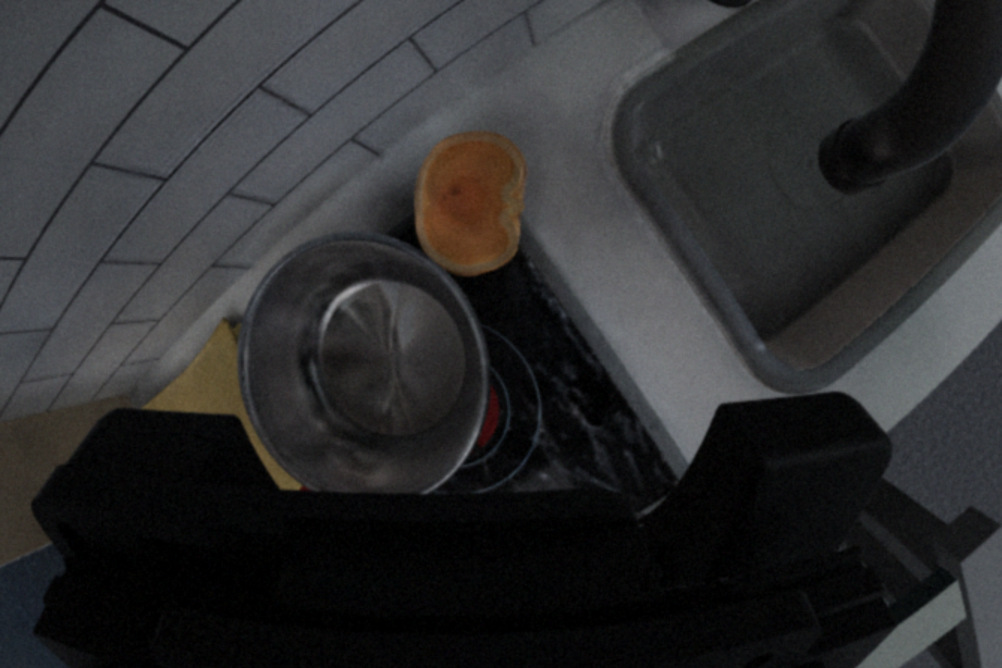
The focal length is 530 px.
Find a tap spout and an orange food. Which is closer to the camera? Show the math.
Tap spout: at (860, 154), depth ≈ 13.3 cm
Orange food: at (480, 214), depth ≈ 22.2 cm
Depths: 13.3 < 22.2
Answer: tap spout
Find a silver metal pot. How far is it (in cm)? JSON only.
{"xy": [349, 392], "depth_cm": 26.6}
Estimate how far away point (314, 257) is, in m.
0.228
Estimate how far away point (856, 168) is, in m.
0.140
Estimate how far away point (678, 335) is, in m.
0.245
